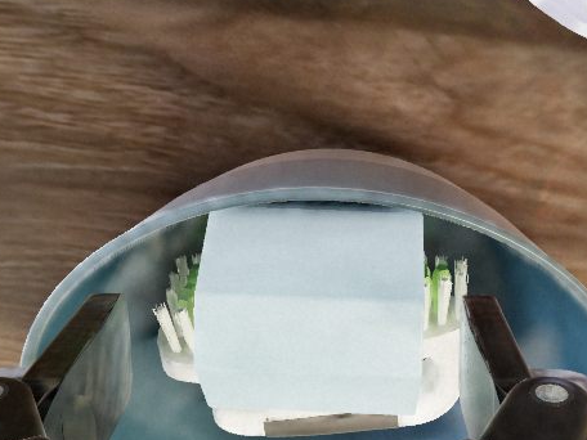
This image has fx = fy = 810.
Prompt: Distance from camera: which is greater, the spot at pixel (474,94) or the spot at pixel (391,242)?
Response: the spot at pixel (474,94)

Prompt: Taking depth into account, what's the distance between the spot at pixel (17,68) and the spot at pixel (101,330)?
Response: 134 mm

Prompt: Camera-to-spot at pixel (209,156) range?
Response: 265 mm

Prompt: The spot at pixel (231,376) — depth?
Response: 186 mm

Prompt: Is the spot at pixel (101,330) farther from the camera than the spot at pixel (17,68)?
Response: no

